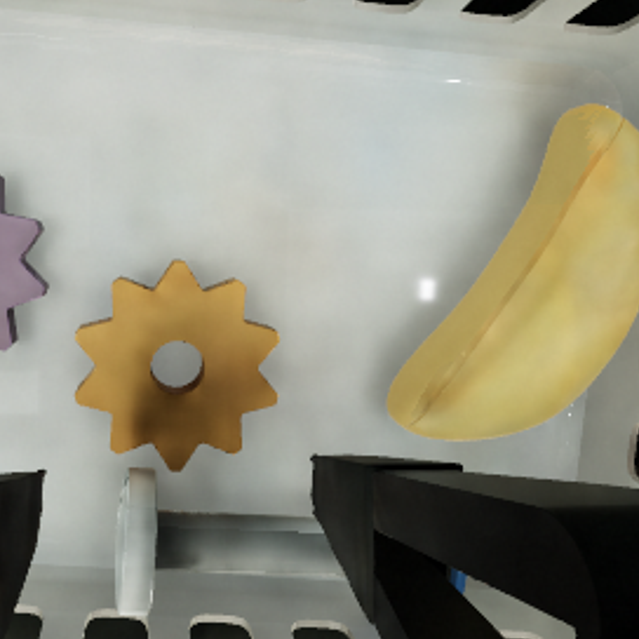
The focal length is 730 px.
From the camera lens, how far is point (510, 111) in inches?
7.97

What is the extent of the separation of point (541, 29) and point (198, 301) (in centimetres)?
10.4

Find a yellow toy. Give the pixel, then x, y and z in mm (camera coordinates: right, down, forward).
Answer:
(527, 370), at (46, 11, 182)

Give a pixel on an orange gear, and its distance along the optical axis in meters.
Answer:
[104,344], 0.175 meters

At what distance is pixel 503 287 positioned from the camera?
0.18 meters

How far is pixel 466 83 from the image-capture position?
0.651 ft

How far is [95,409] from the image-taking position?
18.6 cm

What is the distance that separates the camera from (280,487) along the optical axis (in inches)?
7.90

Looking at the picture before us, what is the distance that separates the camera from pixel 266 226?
19.1 cm

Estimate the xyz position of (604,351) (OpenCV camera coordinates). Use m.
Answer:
(0.064, 0.007, 0.187)

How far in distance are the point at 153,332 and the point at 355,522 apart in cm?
7.8

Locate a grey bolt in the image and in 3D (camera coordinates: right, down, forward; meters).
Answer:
(299,546), at (-0.007, 0.054, 0.180)

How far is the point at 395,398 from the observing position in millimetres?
191

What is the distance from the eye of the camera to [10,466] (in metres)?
0.18

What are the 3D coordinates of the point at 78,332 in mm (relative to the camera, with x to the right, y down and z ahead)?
(-61, 3, 173)
